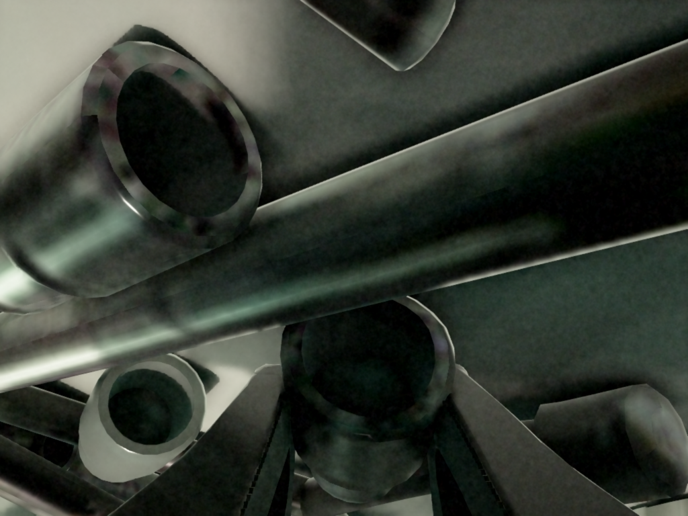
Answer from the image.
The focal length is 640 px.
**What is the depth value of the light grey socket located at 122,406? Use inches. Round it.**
5 inches.

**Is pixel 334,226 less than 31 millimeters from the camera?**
No.

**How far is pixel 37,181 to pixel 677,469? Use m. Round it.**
0.09 meters.

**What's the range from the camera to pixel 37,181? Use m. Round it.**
0.06 meters.

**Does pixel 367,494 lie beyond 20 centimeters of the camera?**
No.

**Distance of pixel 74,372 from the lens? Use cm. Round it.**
11 centimeters.

